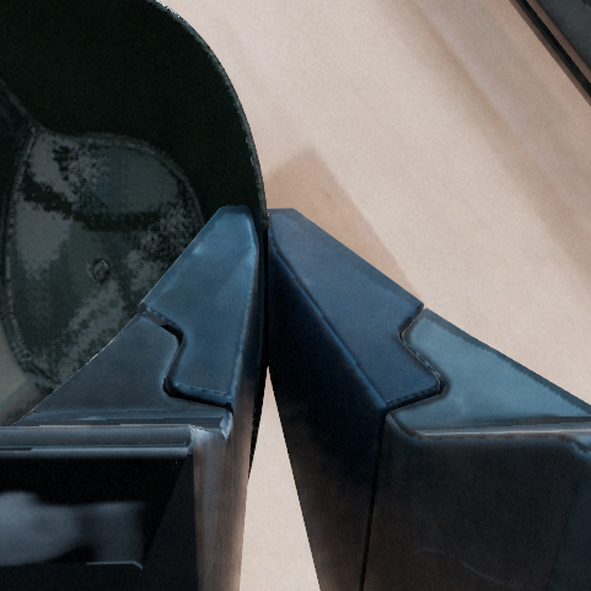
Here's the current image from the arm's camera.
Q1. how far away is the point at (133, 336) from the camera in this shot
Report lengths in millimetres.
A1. 69 millimetres

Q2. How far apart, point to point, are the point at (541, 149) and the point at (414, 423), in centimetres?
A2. 13.7 centimetres

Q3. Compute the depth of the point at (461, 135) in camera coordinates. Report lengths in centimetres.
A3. 18.2 centimetres

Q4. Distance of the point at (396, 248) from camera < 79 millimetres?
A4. no

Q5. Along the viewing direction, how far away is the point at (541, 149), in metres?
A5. 0.180 metres

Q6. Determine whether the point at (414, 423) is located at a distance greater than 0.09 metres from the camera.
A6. no

